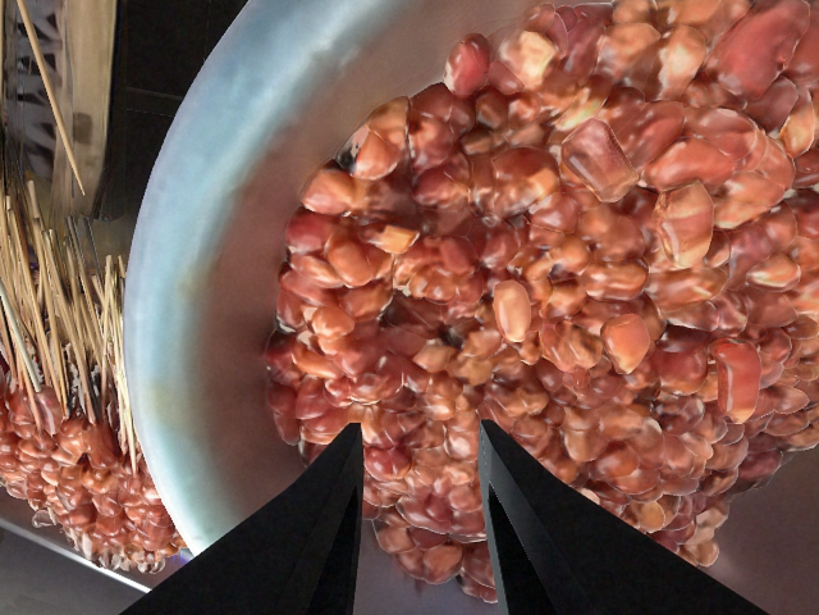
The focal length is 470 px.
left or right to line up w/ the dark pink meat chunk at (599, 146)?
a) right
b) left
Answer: a)
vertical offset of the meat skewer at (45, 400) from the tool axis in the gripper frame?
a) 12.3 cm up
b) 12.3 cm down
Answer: b)
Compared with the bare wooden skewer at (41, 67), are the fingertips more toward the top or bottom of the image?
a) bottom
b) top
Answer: a)
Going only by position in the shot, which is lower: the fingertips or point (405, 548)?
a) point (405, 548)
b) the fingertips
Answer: a)
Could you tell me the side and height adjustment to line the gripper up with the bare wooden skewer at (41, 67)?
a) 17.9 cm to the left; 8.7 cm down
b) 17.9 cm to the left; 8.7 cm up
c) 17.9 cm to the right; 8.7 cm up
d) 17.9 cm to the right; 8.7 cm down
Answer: b)
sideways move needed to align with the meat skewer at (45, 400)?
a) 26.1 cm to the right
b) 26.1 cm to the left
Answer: b)
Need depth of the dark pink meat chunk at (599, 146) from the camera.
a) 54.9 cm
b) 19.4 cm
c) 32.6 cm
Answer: b)
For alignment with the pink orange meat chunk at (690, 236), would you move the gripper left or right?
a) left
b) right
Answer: b)
